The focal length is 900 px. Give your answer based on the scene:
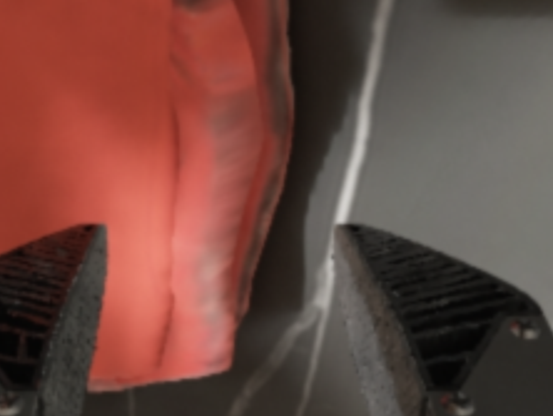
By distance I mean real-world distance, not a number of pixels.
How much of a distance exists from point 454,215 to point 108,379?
146 millimetres

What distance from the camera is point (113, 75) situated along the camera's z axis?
0.26 meters

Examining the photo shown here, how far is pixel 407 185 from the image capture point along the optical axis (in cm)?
30.8

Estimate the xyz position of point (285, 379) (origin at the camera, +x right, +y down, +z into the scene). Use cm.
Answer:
(0.3, 7.1, 37.5)

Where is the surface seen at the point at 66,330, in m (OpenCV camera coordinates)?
(-0.036, 0.021, 0.151)

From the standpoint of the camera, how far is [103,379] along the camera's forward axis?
0.35 metres

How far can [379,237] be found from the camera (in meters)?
0.19

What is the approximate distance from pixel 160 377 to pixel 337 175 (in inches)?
3.88

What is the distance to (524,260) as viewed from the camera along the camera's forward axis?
12.29 inches

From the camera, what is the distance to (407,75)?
28.6cm

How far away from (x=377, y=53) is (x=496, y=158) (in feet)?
0.17

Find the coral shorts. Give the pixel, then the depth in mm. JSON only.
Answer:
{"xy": [43, 8], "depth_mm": 266}

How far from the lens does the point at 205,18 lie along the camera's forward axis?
0.24 meters

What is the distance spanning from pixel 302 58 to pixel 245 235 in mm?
68

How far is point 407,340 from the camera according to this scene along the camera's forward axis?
5.93 inches
